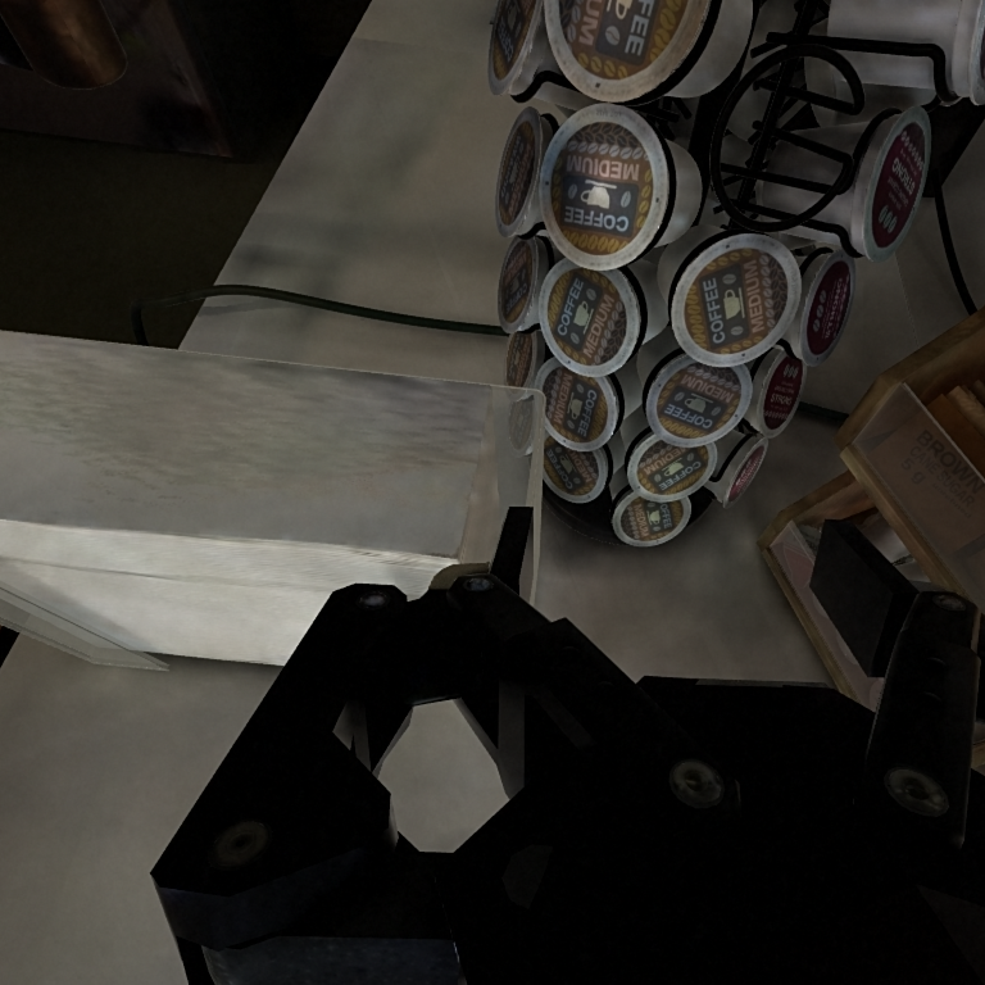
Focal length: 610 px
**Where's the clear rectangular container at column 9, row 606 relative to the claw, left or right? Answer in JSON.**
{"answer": "left"}

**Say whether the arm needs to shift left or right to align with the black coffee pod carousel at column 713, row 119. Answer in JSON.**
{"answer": "right"}

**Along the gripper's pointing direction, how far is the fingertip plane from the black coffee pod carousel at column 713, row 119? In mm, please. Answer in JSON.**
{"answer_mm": 122}

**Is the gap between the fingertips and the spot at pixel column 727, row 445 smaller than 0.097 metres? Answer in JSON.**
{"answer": false}

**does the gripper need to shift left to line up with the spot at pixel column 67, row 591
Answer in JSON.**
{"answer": true}

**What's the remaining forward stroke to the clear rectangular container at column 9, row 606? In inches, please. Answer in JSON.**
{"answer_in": 3.1}

